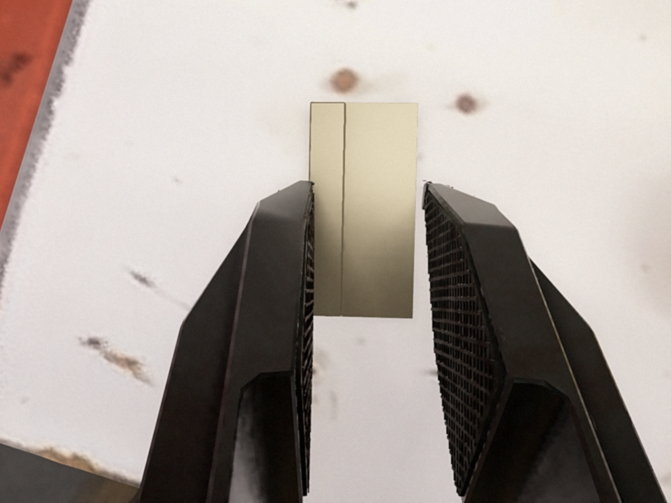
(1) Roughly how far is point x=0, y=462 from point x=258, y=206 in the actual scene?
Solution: approx. 17.2 centimeters
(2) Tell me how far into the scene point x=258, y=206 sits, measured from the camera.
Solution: approx. 8.3 centimeters
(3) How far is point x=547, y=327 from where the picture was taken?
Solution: approx. 6.1 centimeters
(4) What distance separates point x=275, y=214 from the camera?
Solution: approx. 7.9 centimeters
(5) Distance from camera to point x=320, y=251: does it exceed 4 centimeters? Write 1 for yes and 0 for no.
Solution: 1
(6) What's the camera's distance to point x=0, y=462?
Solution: approx. 19.5 centimeters
